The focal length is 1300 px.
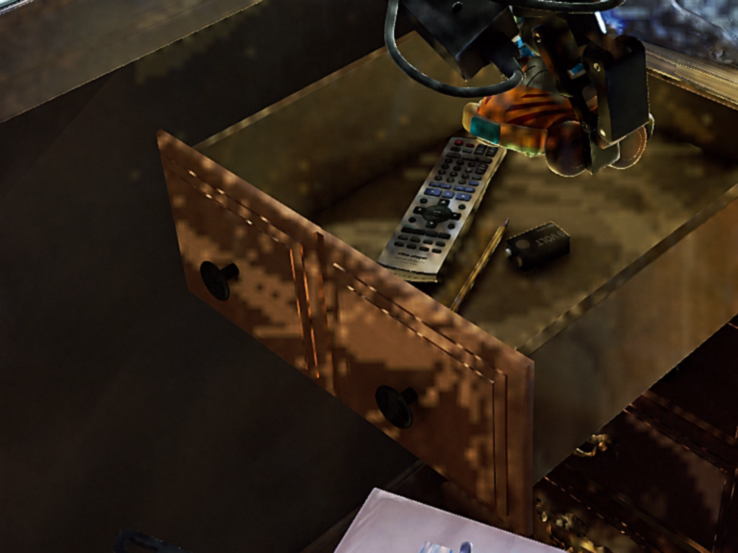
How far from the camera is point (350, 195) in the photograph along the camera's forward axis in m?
1.093

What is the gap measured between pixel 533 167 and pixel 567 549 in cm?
44.0

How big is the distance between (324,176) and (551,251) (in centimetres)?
19.5

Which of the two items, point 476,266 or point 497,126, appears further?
point 476,266

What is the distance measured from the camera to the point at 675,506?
3.879ft

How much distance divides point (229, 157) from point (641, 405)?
441mm

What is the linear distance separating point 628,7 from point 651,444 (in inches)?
16.76

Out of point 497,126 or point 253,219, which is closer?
point 497,126

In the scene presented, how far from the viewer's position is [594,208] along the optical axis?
106.2 centimetres

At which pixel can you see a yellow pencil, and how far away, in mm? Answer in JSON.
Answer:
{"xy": [477, 274], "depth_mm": 993}

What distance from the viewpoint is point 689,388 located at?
1095mm

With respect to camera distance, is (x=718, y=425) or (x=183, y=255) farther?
(x=718, y=425)

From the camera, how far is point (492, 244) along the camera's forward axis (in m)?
1.020

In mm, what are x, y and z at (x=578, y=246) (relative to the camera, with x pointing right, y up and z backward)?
(165, 24, -1024)

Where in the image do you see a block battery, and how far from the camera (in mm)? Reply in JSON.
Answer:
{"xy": [542, 247], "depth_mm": 997}

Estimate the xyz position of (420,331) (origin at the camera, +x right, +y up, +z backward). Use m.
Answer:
(0.031, -0.033, -0.788)

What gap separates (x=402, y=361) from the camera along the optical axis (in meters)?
0.819

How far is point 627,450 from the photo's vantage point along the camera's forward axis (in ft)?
3.915

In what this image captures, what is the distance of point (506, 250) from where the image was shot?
1.005 m
